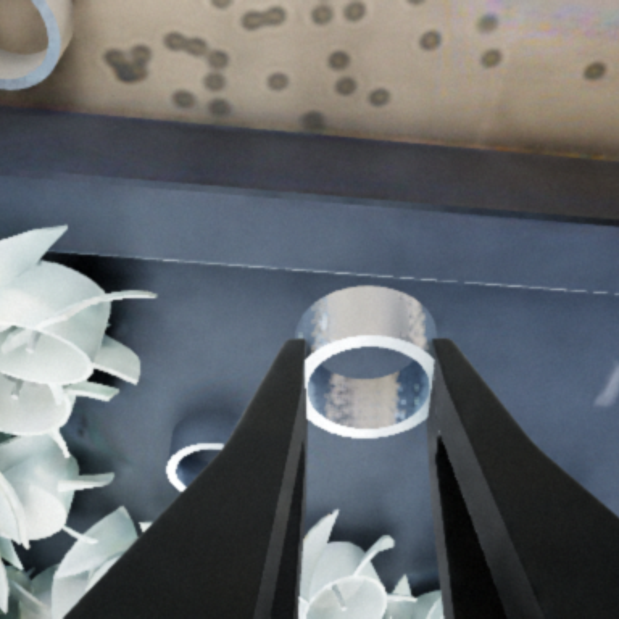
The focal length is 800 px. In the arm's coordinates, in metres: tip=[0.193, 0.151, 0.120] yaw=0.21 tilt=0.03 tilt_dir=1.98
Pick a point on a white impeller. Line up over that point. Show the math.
White impeller: pixel (74, 300)
Where the gripper would land: (362, 236)
Offset right in the image ≈ -0.056 m
Offset up in the image ≈ -0.010 m
Image right, in the arm's axes = (cos(yaw), sin(yaw)) = (cos(0.21), sin(0.21)) = (0.978, 0.208)
Image up, in the arm's axes = (-sin(yaw), cos(yaw)) = (-0.208, 0.978)
Move = offset right * image right + offset up * image up = -0.056 * (0.978, 0.208) + (-0.010) * (-0.208, 0.978) = (-0.053, -0.021) m
New position = tip + move = (0.193, 0.151) + (-0.053, -0.021) = (0.140, 0.130) m
Distance to move = sqrt((-0.053)^2 + (-0.021)^2) = 0.057 m
Lined up before moving (within 0.02 m)? 0.057 >= 0.02, so no
